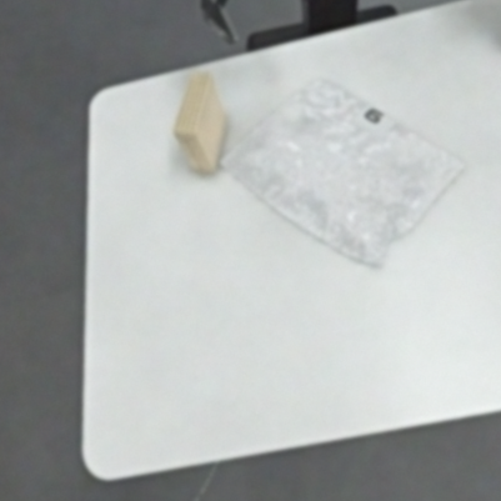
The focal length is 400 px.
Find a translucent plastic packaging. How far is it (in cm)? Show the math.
Pixel: (329, 174)
Edge pixels: (263, 121), (419, 218)
Size in the image = √((419 - 263)² + (218 - 121)²) = 184 px
Actual size ≈ 26.9 cm
Distance = focal length · actual size / size in the image = 400 · 26.9 / 184 = 58.5 cm
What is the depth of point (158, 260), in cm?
55.6
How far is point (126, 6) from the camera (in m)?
2.085
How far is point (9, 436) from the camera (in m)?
1.270
